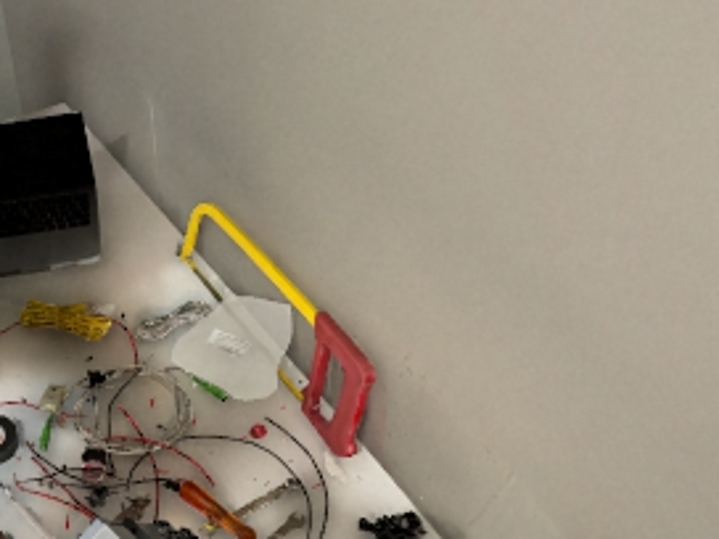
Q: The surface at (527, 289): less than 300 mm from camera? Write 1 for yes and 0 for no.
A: 0
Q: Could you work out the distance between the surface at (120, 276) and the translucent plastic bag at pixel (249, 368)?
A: Approx. 277 mm.
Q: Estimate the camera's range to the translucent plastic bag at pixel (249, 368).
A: Approx. 876 mm.
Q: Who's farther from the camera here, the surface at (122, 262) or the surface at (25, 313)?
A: The surface at (122, 262).
